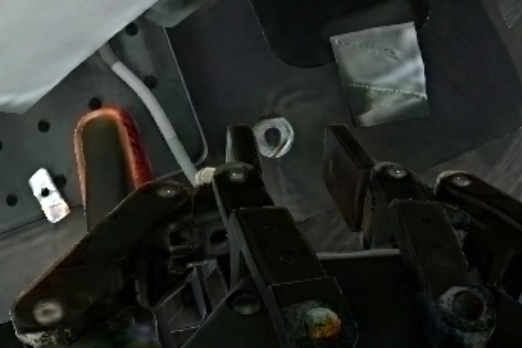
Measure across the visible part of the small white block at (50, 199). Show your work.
Physical span ≈ 2.2 cm
Edges: (35, 173), (61, 218)
Span in pixels = √((61 - 35)² + (218 - 173)²) = 52 px
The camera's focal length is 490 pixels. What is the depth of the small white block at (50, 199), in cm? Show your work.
Distance = focal length × physical span / span in pixels = 490 × 2.2 / 52 = 20.7 cm
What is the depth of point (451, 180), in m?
0.123
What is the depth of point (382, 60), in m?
0.203
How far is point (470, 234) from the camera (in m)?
0.115
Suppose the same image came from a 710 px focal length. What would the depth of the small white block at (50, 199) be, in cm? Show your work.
Distance = focal length × physical span / span in pixels = 710 × 2.2 / 52 = 30.0 cm
